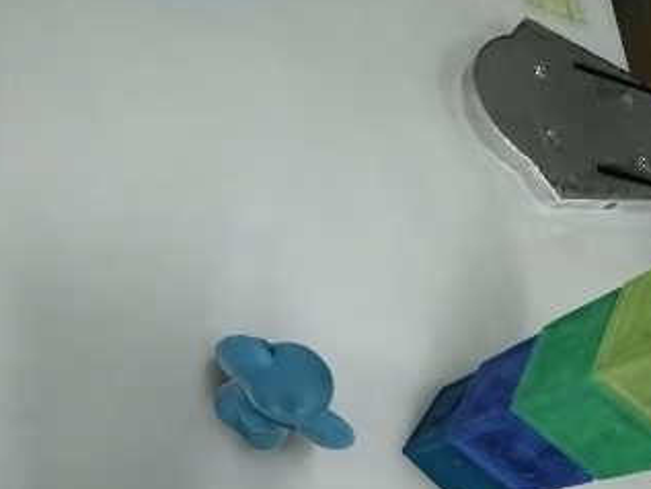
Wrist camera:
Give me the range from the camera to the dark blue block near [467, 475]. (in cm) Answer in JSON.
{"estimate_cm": 35.6}
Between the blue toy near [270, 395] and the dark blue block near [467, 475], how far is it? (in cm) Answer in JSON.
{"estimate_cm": 14.1}
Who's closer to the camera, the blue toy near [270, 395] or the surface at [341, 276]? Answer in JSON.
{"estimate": "blue toy near [270, 395]"}
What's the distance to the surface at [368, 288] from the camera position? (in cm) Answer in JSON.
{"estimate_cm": 42.6}
